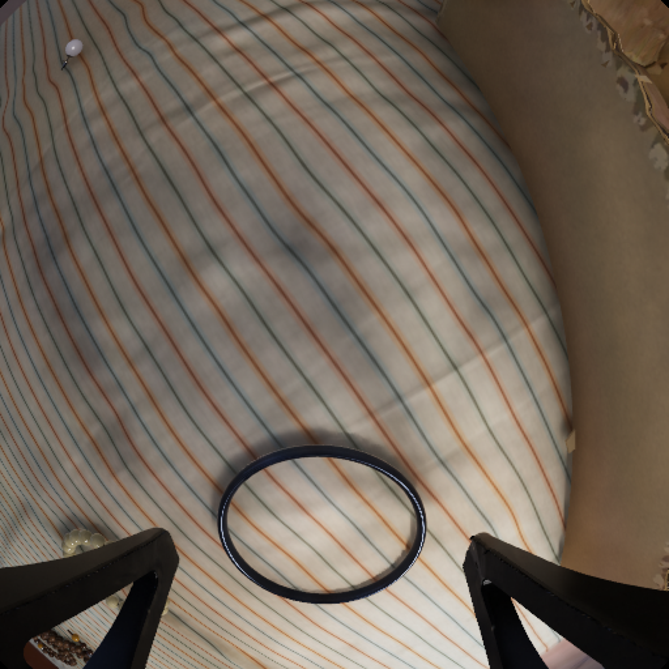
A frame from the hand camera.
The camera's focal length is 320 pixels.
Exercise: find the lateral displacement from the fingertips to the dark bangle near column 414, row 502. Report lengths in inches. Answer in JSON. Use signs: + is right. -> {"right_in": 1.1}
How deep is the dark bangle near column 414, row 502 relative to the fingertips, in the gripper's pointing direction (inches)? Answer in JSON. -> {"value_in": 0.6}
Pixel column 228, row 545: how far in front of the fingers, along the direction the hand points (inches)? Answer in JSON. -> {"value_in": 0.6}
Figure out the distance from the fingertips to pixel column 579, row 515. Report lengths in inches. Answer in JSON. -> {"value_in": 3.8}
